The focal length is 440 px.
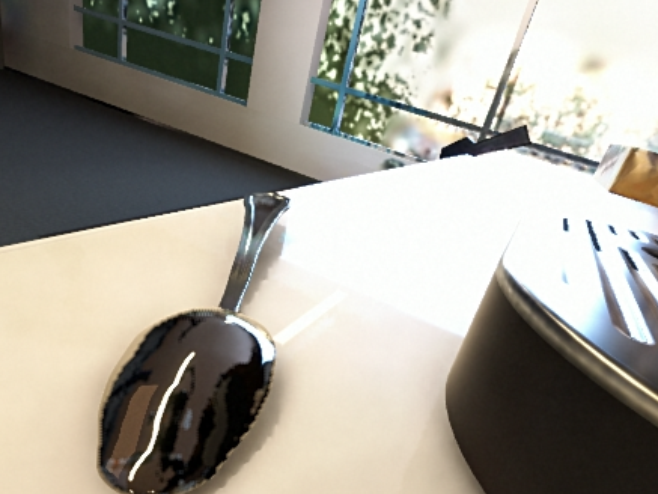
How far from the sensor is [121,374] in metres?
0.092

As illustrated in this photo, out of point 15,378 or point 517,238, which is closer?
point 15,378

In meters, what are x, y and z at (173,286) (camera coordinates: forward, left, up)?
(0.142, 0.048, -0.014)

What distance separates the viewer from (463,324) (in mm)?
166

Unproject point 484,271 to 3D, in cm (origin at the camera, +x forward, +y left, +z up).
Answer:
(23.2, -8.3, -1.4)

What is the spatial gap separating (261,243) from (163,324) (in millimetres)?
69

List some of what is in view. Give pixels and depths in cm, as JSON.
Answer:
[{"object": "metal spoon", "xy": [225, 365], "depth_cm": 9.3}, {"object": "box", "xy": [643, 181], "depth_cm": 88.8}]

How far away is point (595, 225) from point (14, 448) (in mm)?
215

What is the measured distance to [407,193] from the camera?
0.377 meters

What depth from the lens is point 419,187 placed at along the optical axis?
41.8 centimetres

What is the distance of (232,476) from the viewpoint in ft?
0.261

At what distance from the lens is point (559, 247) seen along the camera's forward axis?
0.132 m

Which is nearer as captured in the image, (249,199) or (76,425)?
(76,425)

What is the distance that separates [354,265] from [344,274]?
0.54 inches

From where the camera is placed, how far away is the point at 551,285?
0.310ft

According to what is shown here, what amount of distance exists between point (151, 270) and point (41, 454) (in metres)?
0.078

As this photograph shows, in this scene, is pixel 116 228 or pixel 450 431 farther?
pixel 116 228

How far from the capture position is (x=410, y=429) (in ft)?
0.337
